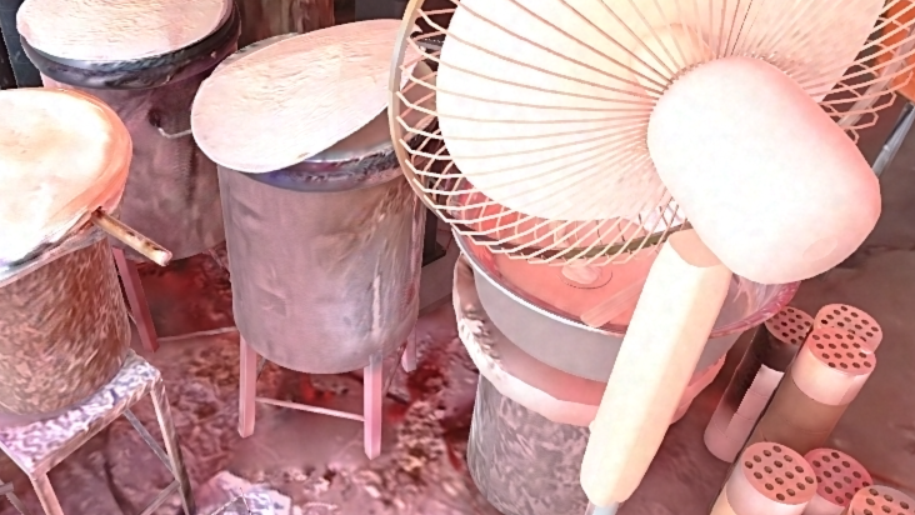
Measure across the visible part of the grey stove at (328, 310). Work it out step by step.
True size ~ 35.4 cm
Edge pixels: (234, 314), (418, 307)
Size in the image = sqrt((418 - 234)**2 + (314 - 307)**2) = 184 px
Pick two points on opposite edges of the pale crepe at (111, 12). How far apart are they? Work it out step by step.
True size ~ 38.0 cm
Edge pixels: (16, 20), (227, 4)
Size in the image = sqrt((227 - 16)**2 + (20 - 4)**2) = 212 px
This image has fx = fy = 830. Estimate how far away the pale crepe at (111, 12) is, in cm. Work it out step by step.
Depth = focal length * true size / size in the image = 830 * 38.0 / 212 = 148.8 cm
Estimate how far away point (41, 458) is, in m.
1.24
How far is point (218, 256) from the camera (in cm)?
218.3
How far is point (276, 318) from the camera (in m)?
1.48
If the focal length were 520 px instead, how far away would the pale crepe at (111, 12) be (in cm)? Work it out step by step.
Depth = focal length * true size / size in the image = 520 * 38.0 / 212 = 93.2 cm
